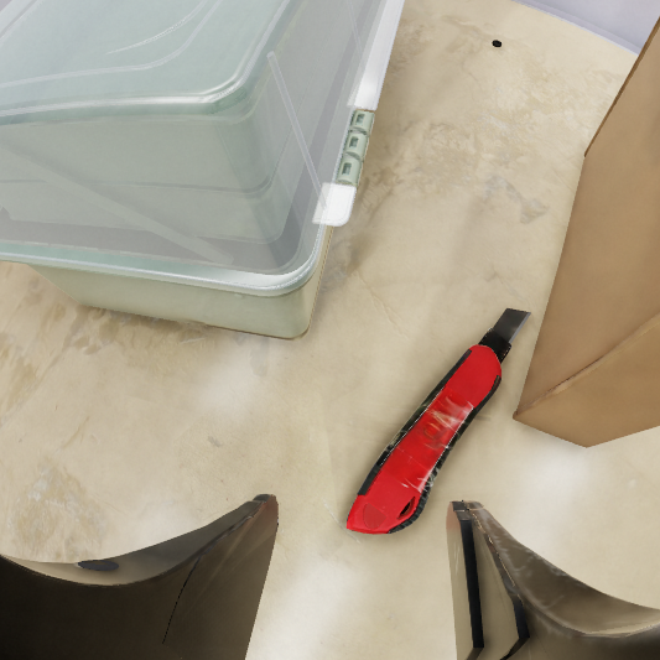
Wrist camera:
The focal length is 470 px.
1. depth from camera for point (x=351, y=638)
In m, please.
Approx. 0.247 m.
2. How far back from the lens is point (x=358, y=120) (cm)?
Approx. 24.4 cm.
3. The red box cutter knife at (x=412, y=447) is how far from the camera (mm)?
Approx. 272 mm.
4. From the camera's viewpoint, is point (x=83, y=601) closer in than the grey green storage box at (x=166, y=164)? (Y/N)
Y.
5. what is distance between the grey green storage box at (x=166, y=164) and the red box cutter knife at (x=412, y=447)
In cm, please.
Approx. 20.7 cm.
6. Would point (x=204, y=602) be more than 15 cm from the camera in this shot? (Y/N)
N.
